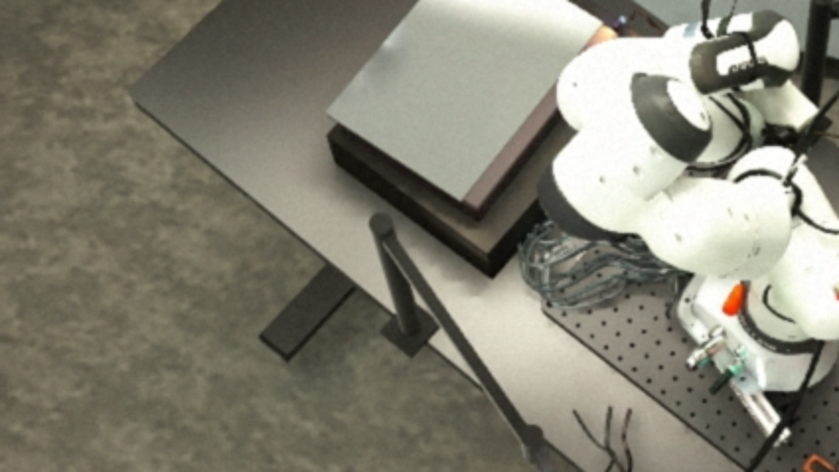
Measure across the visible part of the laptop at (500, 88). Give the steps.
Real size ≈ 27.4 cm
Edges: (406, 15), (552, 129)
Size in the image = √((552 - 406)² + (129 - 15)²) = 185 px
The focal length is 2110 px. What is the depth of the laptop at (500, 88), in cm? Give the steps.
Distance from the camera = focal length · real size / size in the image = 2110 · 27.4 / 185 = 312.5 cm
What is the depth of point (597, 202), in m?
2.313
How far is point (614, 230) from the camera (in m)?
2.343
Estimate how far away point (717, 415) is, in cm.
284.3
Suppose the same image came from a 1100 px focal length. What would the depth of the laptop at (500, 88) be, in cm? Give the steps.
Distance from the camera = focal length · real size / size in the image = 1100 · 27.4 / 185 = 162.9 cm
